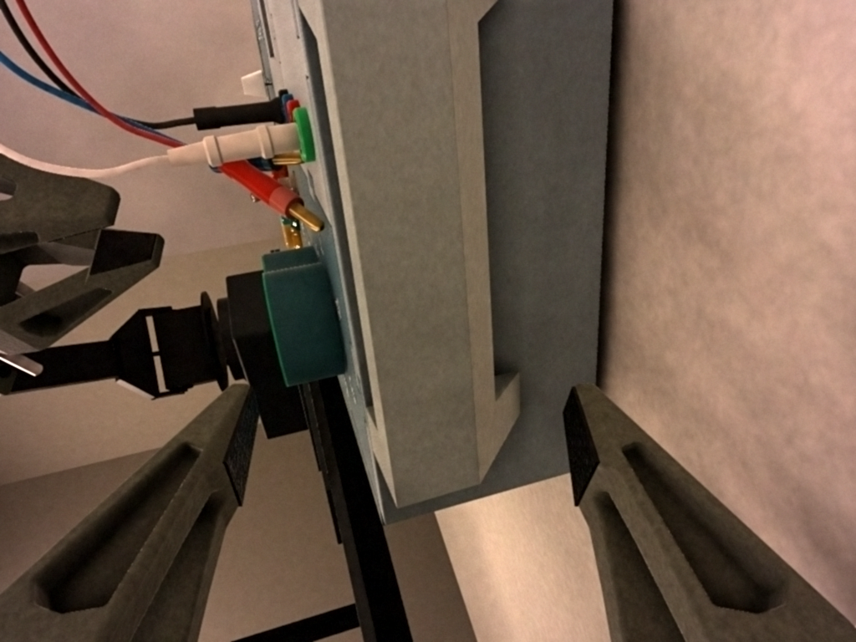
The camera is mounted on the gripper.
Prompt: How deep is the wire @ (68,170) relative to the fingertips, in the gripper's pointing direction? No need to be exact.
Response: 2 inches more.

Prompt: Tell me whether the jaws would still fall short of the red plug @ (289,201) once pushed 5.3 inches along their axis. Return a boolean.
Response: false

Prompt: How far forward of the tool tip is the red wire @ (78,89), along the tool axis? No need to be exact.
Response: Estimated 4 inches.

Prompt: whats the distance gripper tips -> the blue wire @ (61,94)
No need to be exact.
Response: Estimated at 6 inches.

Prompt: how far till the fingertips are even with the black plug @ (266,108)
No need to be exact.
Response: Estimated 5 inches.

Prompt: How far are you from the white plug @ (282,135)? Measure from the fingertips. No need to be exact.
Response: The white plug @ (282,135) is 3 inches away.

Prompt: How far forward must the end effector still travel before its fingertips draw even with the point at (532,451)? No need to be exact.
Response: About 1 inch.

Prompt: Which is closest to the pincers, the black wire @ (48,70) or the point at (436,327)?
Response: The point at (436,327).

